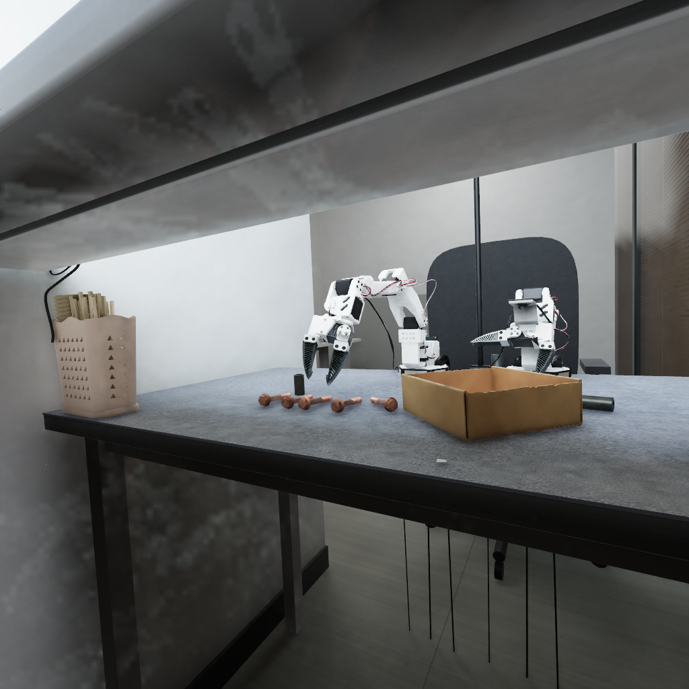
- Is the point at (430, 635) less than 46 cm out from the lens? Return a boolean.
- False
- Is the point at (547, 109) less than 10 cm out from the lens? Return a boolean.
- False
- Is the basket @ (69, 329) less than 40 cm out from the lens? Return a boolean.
- False
- Is the point at (329, 194) less than 20 cm out from the lens? Return a boolean.
- False
